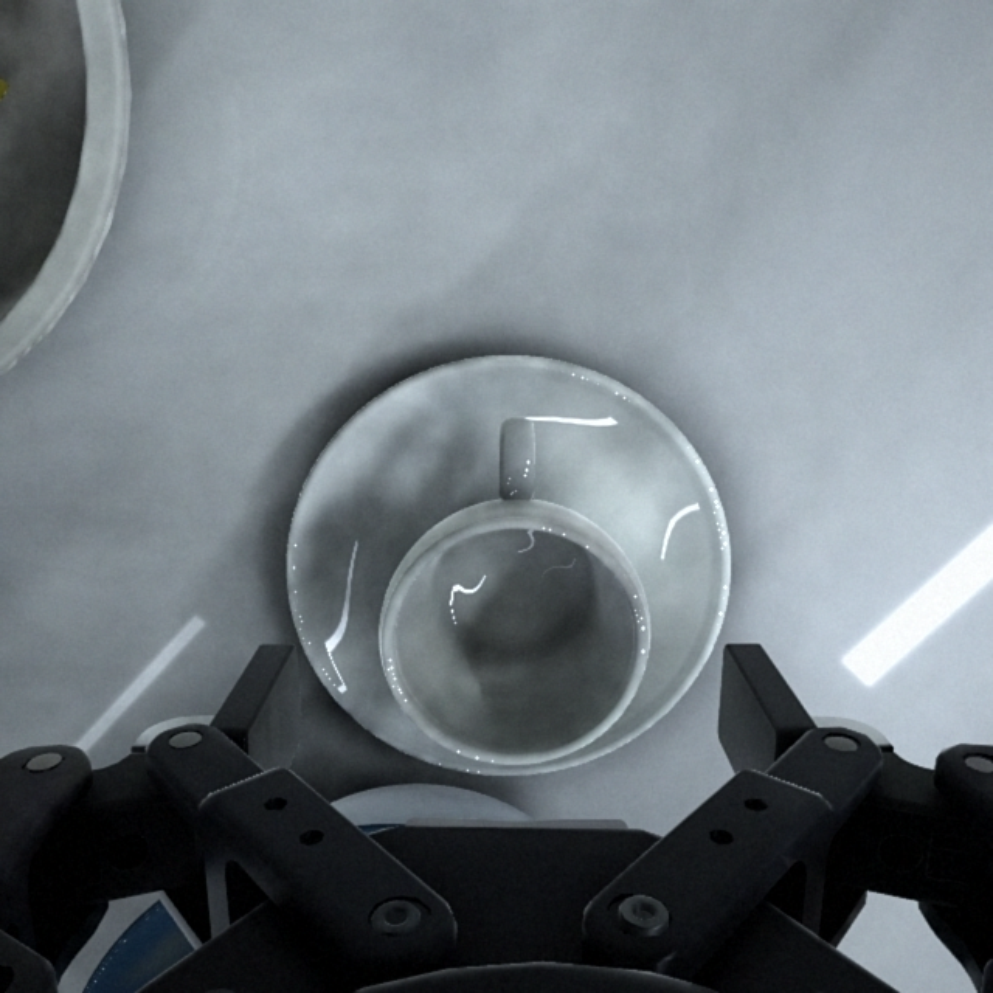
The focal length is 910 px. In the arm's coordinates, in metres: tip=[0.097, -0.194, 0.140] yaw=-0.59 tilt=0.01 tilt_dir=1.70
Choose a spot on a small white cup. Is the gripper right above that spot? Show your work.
Small white cup: pixel (487, 593)
Where the gripper would land: (507, 572)
Error right in the picture ≈ -0.006 m
Error up in the picture ≈ -0.006 m
Picture right, in the arm's axes = (cos(yaw), sin(yaw)) = (cos(-0.59), sin(-0.59)) = (0.831, -0.556)
Picture up, in the arm's axes = (-sin(yaw), cos(yaw)) = (0.556, 0.831)
Move = error right × picture right + error up × picture up = -0.006 × (0.831, -0.556) + (-0.006) × (0.556, 0.831) = (-0.008, -0.002) m
Goal = tip + move = (0.097, -0.194) + (-0.008, -0.002) = (0.089, -0.196) m
Distance to move = √((-0.008)² + (-0.002)²) = 0.008 m
Lined up (within 0.02 m)? 0.008 < 0.02, so yes
